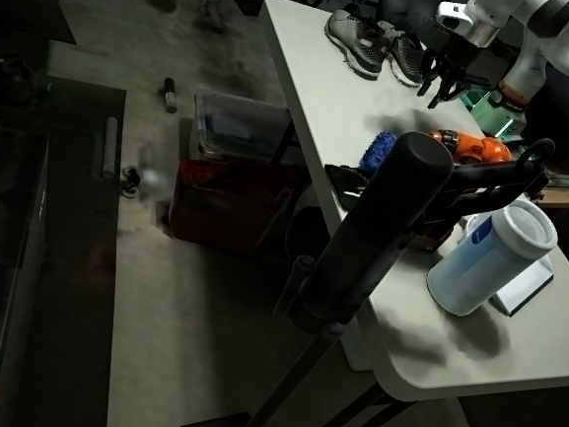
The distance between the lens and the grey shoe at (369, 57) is 1.31 m.
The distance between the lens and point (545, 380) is 0.86 m.
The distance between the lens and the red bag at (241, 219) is 1.75 m.
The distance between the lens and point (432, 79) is 1.11 m.
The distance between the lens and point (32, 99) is 2.02 m.
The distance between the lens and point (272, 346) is 1.69 m.
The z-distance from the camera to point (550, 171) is 1.72 m.
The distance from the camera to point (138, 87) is 2.34 m.
